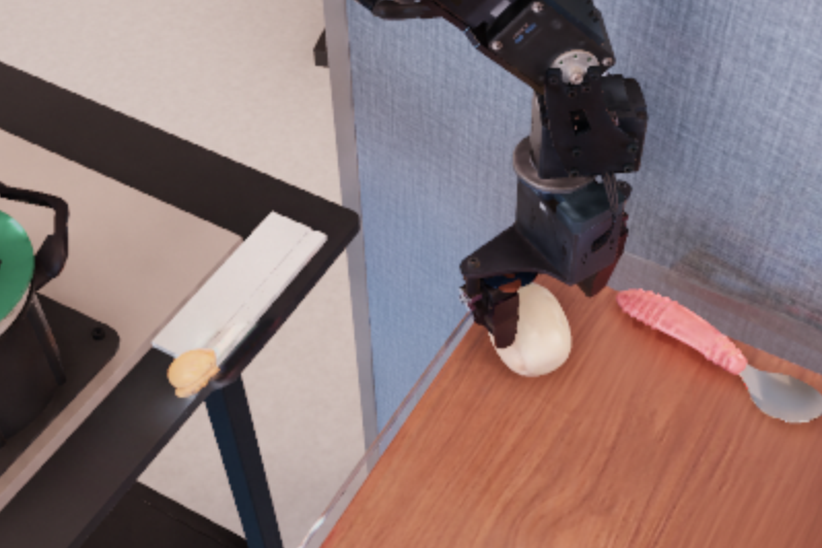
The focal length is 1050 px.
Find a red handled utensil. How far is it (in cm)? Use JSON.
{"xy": [660, 314], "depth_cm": 59.2}
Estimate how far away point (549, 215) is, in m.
0.48
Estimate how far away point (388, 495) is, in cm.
53.3
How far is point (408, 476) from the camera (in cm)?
54.0
